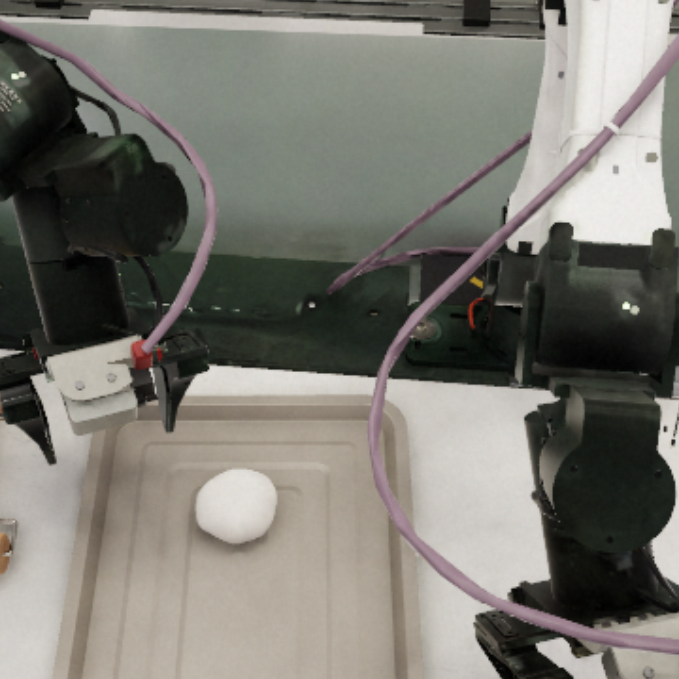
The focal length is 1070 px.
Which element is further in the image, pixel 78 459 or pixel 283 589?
pixel 78 459

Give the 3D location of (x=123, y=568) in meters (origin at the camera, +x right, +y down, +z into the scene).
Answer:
(-0.165, 0.175, 0.802)

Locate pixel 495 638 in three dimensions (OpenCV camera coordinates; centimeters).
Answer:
(8.8, 16.9, 60.6)

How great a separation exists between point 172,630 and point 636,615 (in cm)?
34.7

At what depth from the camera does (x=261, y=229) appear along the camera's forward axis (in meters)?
1.052

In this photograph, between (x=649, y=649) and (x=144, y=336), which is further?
(x=144, y=336)

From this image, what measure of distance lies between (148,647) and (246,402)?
0.226 meters

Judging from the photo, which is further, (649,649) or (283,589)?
(283,589)

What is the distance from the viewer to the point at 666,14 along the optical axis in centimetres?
58.3

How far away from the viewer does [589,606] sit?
58.2cm

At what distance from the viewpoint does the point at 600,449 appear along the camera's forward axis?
505mm

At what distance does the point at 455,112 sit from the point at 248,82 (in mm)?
235

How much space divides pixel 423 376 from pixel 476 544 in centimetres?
16.7

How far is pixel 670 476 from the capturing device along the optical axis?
0.504 meters

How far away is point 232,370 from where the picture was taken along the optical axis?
3.069 feet

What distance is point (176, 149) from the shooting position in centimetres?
113.3

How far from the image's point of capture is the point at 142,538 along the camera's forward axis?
2.686 feet
